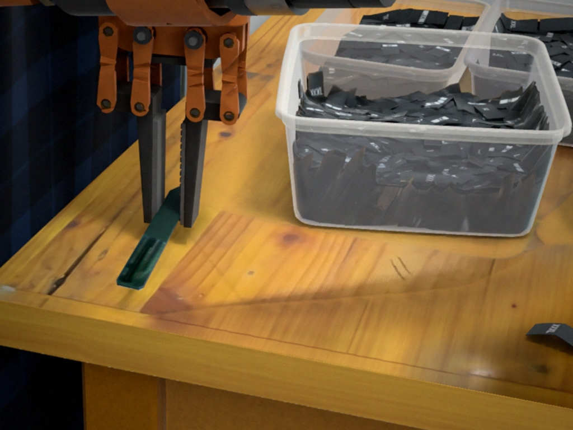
**Question:** Camera-to-black labels at column 438, row 98 range (cm)? Digits only.
**Answer:** 91.6

**Question:** Compute the norm of the vector from the dark green strip at column 139, row 262 to the small dark size label at column 558, row 327. (in cm) Digits only.
**Answer:** 22.4

**Question:** Any idea how far the black labels at column 438, row 98 is from the clear tub at column 426, row 174 (cm)? Digits only.
**Answer:** 13.9

**Question:** distance camera the dark green strip at column 139, row 262
(in cm) Digits only.
**Answer:** 72.8

**Question:** Say the depth of the small dark size label at column 558, row 327. (in cm) Digits only.
**Answer:** 71.0

**Question:** Which is nearer to us in this shot, the clear tub at column 426, row 174 or the point at column 413, row 387?
**Answer:** point at column 413, row 387

**Question:** From the point at column 356, row 359, how far is the point at column 120, row 82 (cm)? Digits only.
**Answer:** 21.4

**Question:** How far away from the viewer does the point at column 356, row 359 sit (cm)? Digits only.
**Answer:** 69.1

